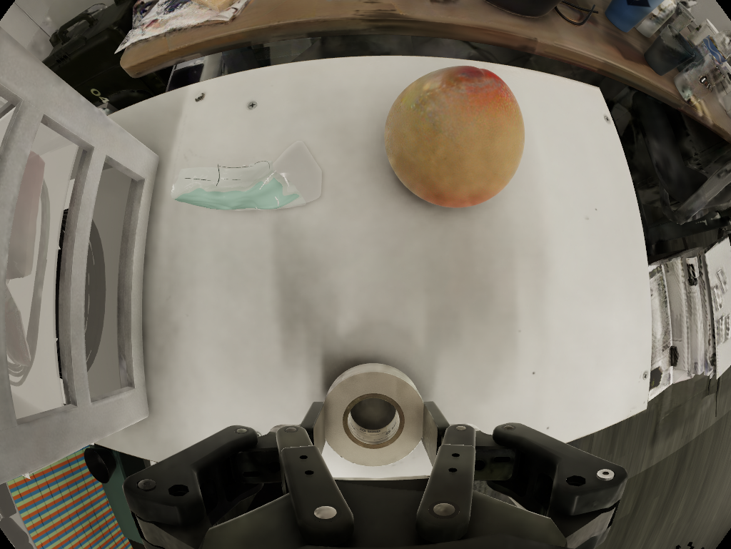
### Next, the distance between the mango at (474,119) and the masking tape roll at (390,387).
12.7 cm

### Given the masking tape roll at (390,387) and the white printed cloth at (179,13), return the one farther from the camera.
The white printed cloth

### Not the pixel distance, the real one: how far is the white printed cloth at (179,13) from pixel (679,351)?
127.3 cm

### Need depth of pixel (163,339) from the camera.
17.0 cm

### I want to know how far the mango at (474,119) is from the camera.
10.6 cm

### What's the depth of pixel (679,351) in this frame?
48.1 cm

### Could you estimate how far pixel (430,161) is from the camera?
12.7 cm

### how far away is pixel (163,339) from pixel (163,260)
5.2 cm

